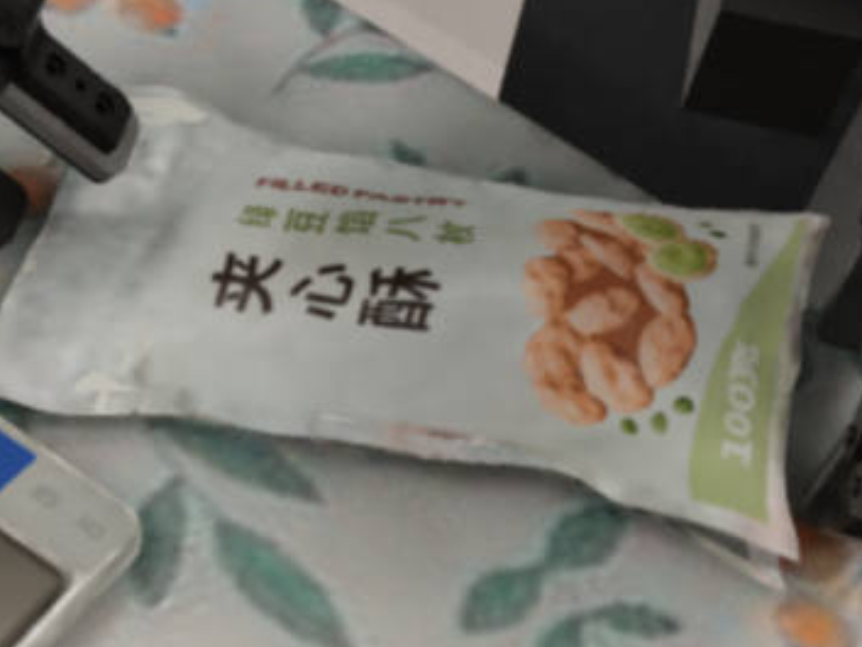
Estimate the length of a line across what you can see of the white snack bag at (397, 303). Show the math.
Real span ≈ 20.1 cm
Opposite edges: (46, 218), (791, 400)
Apparent span = √((791 − 46)² + (400 − 218)²) = 767 px
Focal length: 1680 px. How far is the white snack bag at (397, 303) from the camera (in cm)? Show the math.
Distance from the camera = focal length × real span / apparent span = 1680 × 20.1 / 767 = 44.0 cm
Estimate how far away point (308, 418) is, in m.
0.432
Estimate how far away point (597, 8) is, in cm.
65.7
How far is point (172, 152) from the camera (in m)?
0.477
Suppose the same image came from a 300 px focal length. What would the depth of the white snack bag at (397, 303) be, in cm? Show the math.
Distance from the camera = focal length × real span / apparent span = 300 × 20.1 / 767 = 7.9 cm
